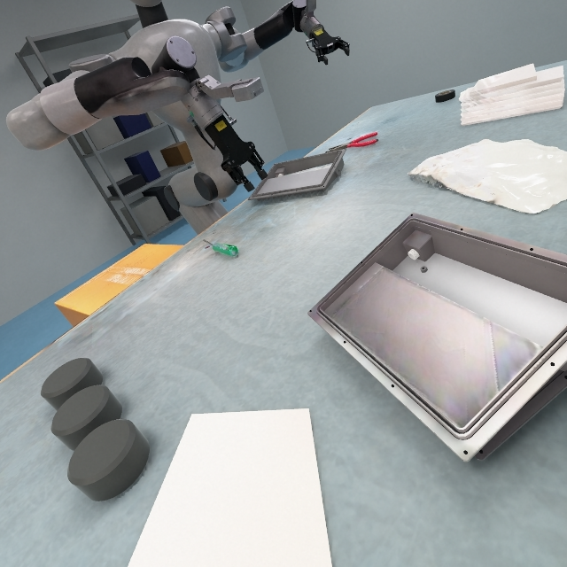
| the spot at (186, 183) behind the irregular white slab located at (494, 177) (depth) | 81 centimeters |
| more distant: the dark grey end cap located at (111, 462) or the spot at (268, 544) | The dark grey end cap located at (111, 462) |
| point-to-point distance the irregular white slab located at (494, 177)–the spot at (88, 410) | 65 centimeters |
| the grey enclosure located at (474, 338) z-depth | 28 centimeters |
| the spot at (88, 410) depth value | 40 centimeters |
